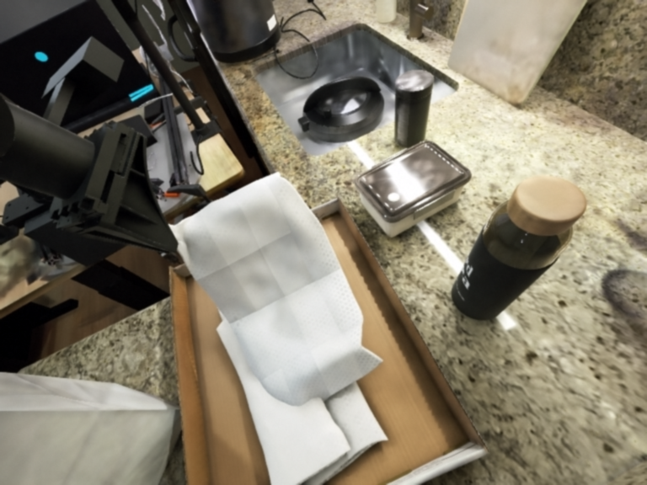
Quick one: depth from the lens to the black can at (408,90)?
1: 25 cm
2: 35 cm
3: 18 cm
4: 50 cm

4

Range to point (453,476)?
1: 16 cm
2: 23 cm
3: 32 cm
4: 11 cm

3

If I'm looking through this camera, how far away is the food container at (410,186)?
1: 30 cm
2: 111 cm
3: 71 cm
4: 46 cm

4

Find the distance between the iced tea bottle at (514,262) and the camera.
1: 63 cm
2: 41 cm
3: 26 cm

3

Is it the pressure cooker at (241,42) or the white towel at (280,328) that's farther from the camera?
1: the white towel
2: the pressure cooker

2

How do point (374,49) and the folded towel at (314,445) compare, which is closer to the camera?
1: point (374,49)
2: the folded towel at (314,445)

2

